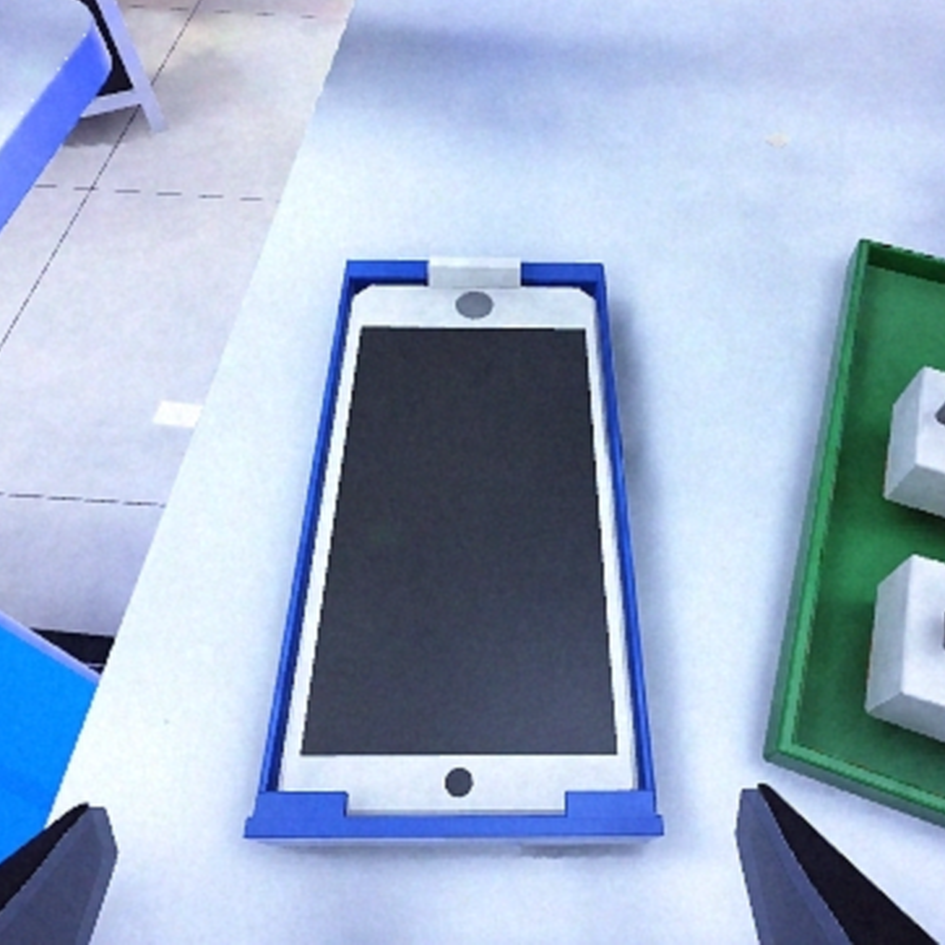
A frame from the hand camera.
Q1. How far apart are the fingertips and the phone near column 508, row 469? (in inches)
A1. ~3 in.

Q2. How far apart are the fingertips and the blue case near column 303, row 821? (in inches)
A2. ~1 in.

Q3. How far apart are the fingertips and point column 847, row 680? (in inches)
A3. ~3 in.

